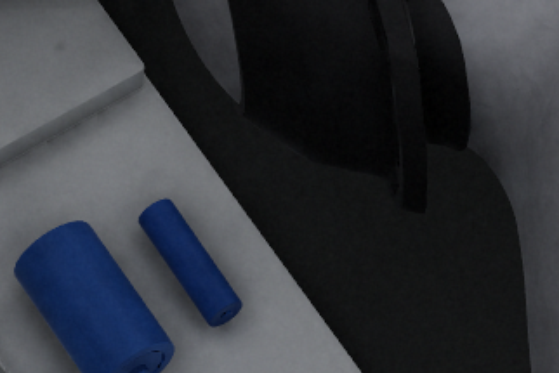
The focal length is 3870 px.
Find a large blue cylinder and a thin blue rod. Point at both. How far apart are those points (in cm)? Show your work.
Large blue cylinder: pixel (89, 276), depth: about 138.2 cm
Thin blue rod: pixel (162, 214), depth: about 141.4 cm
Difference across the image: about 3.5 cm
Depth difference = 141.4 - 138.2 = 3.2 cm
Total distance = sqrt(difference across the image^2 + depth difference^2) = sqrt(3.5^2 + 3.2^2) = 4.7 cm
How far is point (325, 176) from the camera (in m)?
1.447
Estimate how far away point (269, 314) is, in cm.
141.5
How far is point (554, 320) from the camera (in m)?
0.858
